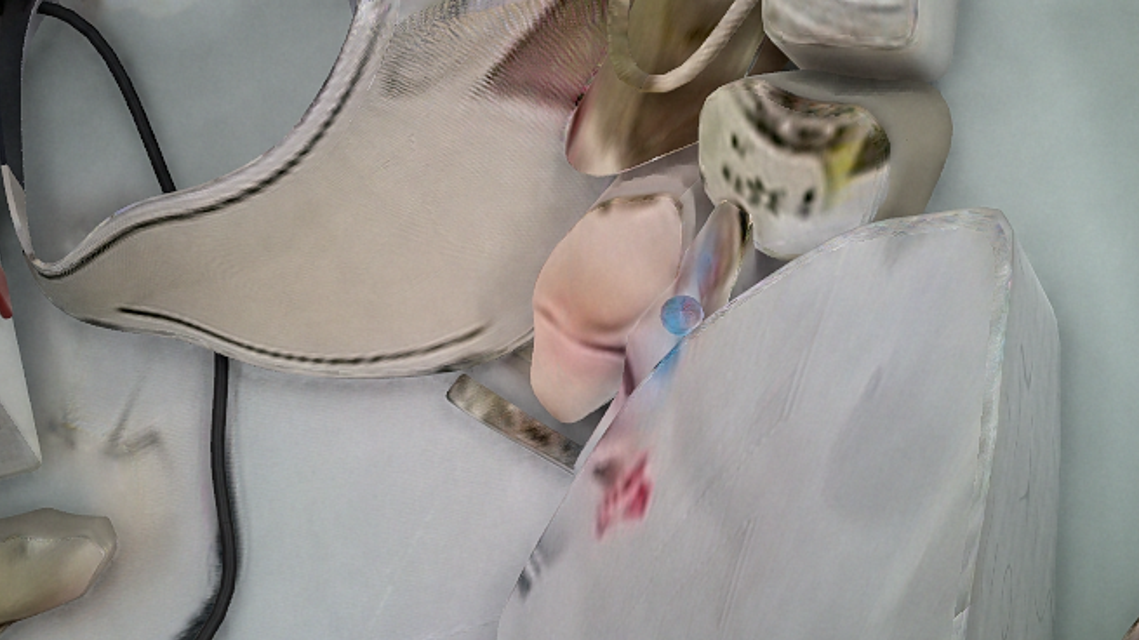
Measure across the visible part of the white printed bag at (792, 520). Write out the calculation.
Actual size ≈ 19.9 cm
Opposite edges: (549, 520), (1057, 520)
Apparent size = 1057 - 549 = 508 px
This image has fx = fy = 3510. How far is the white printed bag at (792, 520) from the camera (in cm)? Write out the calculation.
Distance = focal length × actual size / apparent size = 3510 × 19.9 / 508 = 137.5 cm
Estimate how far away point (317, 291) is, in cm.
141.4
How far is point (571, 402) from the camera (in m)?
1.418
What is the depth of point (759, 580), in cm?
131.6
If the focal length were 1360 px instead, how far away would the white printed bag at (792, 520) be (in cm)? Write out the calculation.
Distance = focal length × actual size / apparent size = 1360 × 19.9 / 508 = 53.3 cm
